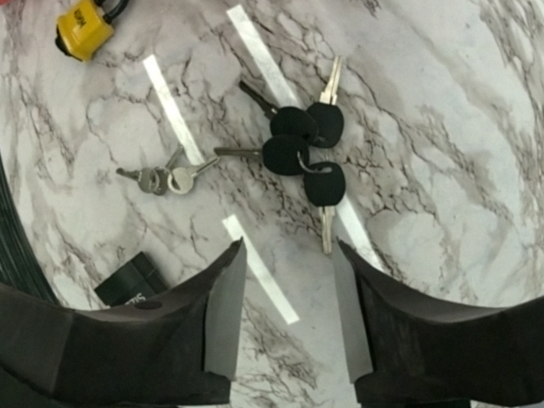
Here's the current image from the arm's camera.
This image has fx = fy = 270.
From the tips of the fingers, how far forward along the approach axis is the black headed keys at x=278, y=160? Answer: 5.4 cm.
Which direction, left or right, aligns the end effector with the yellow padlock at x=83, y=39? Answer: Left.
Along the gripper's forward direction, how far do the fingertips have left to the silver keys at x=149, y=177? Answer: 5.1 cm.
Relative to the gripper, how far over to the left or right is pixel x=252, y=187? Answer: 2.7 cm left.
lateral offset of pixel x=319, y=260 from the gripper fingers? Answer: 1.7 cm right.
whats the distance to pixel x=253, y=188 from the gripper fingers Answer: 6.0 cm.
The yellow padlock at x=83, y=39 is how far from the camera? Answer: 14.1 cm.
